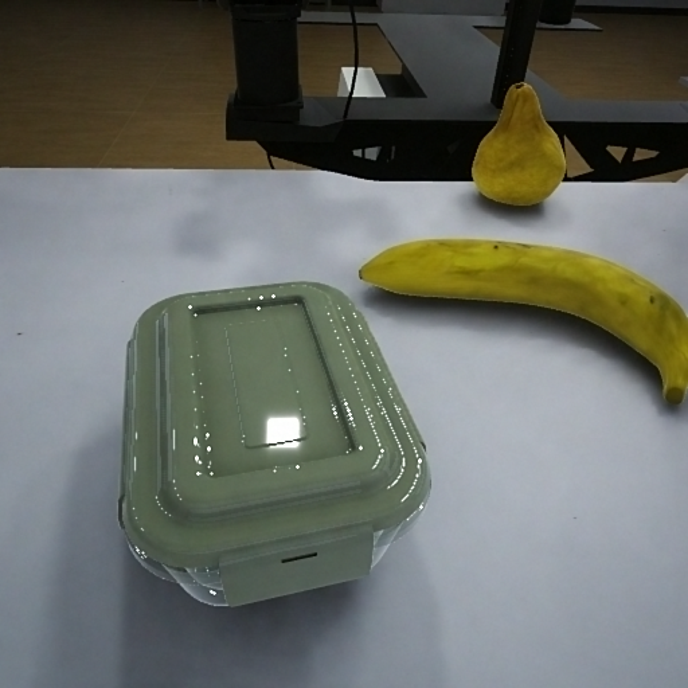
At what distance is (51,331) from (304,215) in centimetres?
21.1

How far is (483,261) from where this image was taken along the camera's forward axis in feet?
1.137

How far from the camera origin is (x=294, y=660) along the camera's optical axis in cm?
19.7

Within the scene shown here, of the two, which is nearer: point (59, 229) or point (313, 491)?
point (313, 491)

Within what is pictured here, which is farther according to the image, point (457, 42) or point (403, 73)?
point (403, 73)

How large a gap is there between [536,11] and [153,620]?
0.750m

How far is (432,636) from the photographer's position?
0.205 metres

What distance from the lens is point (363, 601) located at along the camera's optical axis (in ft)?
0.702

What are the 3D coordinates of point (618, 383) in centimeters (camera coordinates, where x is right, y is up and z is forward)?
(15.1, -2.2, 31.5)

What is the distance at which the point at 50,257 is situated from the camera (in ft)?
1.299

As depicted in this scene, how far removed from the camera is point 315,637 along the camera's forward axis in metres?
0.203

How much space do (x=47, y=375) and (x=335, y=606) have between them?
19.6 cm

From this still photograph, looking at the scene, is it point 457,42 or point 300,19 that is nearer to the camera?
point 457,42

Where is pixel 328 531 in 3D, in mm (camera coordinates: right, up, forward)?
(-5, -57, 175)

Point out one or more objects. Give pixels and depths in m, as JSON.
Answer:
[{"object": "yellow banana", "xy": [648, 317], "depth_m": 0.317}, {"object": "clear lunch box", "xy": [206, 579], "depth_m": 0.170}, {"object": "green lid", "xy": [293, 449], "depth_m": 0.194}, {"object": "yellow pear", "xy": [527, 176], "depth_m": 0.456}]

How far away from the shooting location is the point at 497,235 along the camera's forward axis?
1.462 ft

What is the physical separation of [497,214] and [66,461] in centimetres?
37.0

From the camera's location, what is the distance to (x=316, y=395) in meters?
0.214
